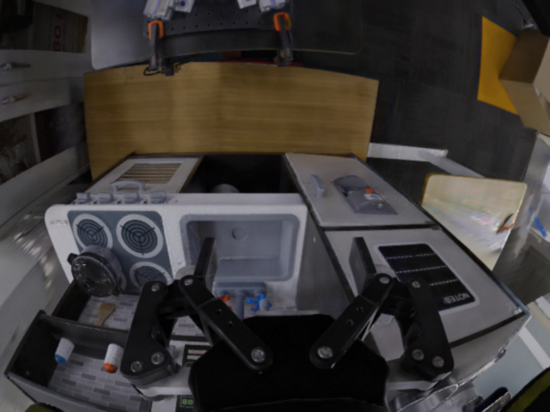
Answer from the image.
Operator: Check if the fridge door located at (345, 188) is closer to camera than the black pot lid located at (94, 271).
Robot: no
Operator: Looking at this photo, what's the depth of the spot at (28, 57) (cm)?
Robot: 52.0
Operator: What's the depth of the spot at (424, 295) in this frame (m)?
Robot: 0.115
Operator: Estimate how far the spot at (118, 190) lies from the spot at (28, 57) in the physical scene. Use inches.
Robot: 25.9
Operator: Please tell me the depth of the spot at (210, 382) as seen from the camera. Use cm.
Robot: 8.2
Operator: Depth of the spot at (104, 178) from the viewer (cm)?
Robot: 68.7
